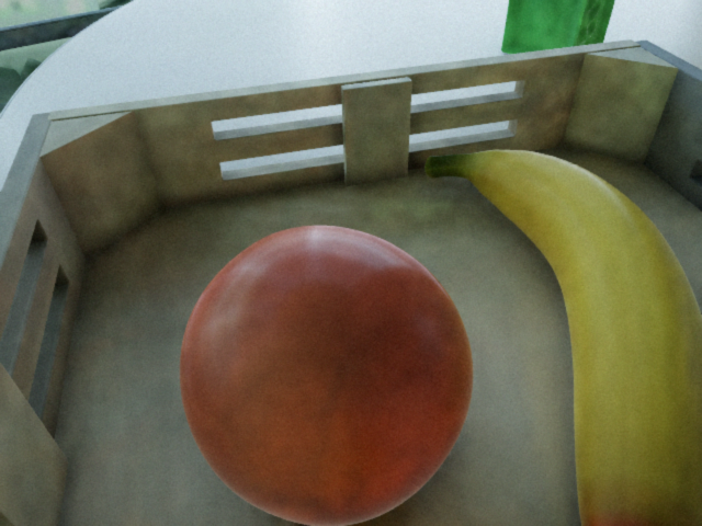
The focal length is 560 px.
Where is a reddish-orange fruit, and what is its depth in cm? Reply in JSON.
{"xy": [296, 416], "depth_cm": 10.6}
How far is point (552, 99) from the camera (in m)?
0.272
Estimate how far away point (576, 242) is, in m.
0.180
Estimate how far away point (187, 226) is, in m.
0.247
